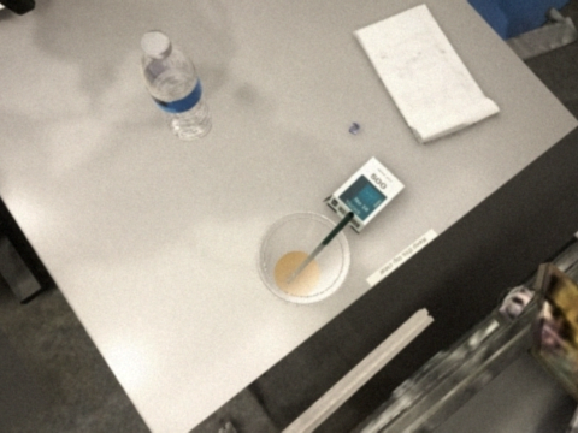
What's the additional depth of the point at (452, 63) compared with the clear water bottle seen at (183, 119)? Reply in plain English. About 11.0 cm.
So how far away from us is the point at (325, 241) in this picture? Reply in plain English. Somewhere near 45.0 cm.
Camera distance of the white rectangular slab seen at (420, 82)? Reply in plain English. That's 67.9 cm.
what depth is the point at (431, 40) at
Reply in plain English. Around 69.7 cm.
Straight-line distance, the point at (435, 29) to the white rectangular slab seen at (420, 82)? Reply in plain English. Somewhere around 10.0 cm.
